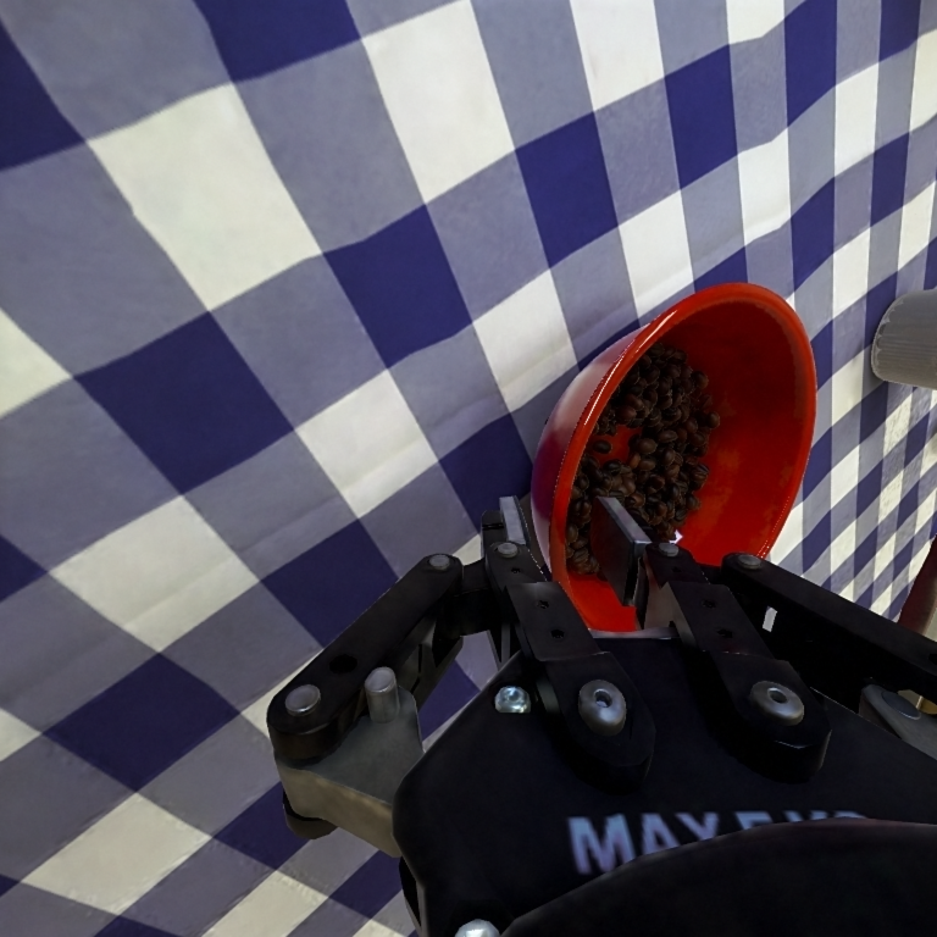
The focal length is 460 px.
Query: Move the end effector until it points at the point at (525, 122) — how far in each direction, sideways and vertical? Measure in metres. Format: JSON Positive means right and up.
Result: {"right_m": -0.011, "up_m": 0.137}
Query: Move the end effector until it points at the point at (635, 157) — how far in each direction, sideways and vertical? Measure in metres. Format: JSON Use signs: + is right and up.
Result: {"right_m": 0.039, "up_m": 0.133}
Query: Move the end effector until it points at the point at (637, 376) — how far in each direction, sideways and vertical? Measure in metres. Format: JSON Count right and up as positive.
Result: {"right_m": 0.043, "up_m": 0.045}
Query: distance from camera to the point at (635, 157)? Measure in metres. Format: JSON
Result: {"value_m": 0.194}
